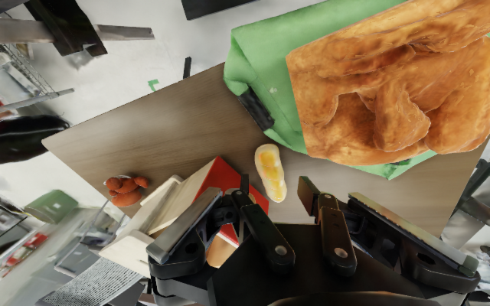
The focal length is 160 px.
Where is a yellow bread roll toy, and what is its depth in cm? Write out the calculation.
Pixel: (270, 151)
Endpoints: (260, 176), (283, 170)
Size in the image = √((283 − 260)² + (176 − 170)²) = 24 px
Actual size ≈ 3.1 cm
Depth = focal length × actual size ÷ size in the image = 160 × 3.1 ÷ 24 = 20.7 cm
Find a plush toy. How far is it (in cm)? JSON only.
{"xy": [119, 189], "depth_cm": 28.4}
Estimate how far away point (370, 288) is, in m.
0.061
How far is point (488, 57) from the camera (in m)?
0.078
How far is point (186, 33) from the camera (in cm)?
77.2
